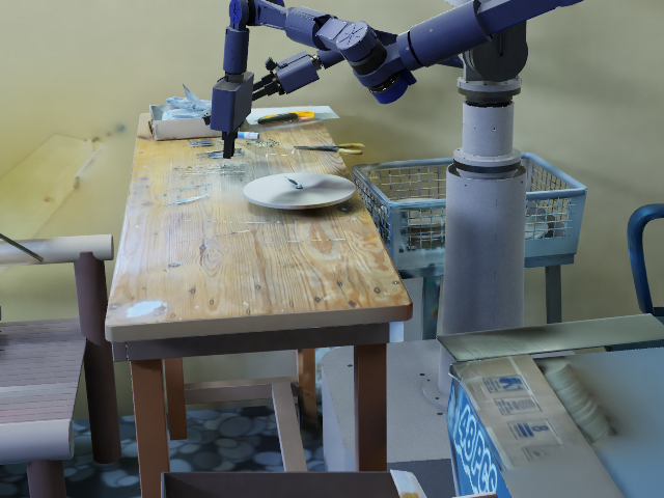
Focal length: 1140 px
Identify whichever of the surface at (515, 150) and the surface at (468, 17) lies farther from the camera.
Comparing how far the surface at (515, 150) and the surface at (468, 17) are from the camera, the farther is the surface at (515, 150).
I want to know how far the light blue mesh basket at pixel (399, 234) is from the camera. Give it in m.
In camera coordinates, the light blue mesh basket at pixel (399, 234) has a depth of 2.59 m.
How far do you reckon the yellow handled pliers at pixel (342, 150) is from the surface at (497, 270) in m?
The distance from the yellow handled pliers at pixel (342, 150) to the surface at (497, 270) is 0.41 m.
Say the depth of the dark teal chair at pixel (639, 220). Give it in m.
From where the picture was taken, the dark teal chair at pixel (639, 220) is about 2.45 m away.
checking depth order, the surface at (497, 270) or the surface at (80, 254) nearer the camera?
Looking at the surface at (497, 270) and the surface at (80, 254), the camera sits closer to the surface at (497, 270).
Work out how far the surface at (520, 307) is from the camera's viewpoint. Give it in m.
The camera is separated from the surface at (520, 307) by 2.36 m.
